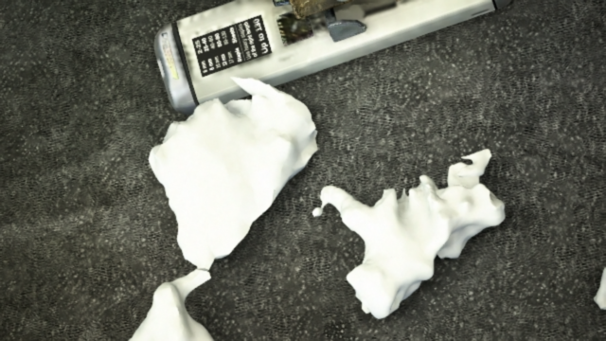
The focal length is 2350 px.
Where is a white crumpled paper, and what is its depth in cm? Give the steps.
Position in the image: (218, 188)
Edge pixels: (176, 217), (283, 92)
Apparent size = sqrt((283 - 176)^2 + (217 - 92)^2) = 165 px
True size ≈ 14.3 cm
Depth = focal length * true size / apparent size = 2350 * 14.3 / 165 = 203.7 cm
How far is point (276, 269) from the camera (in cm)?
195.4
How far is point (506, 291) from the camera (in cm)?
190.0
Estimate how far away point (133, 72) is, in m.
2.056
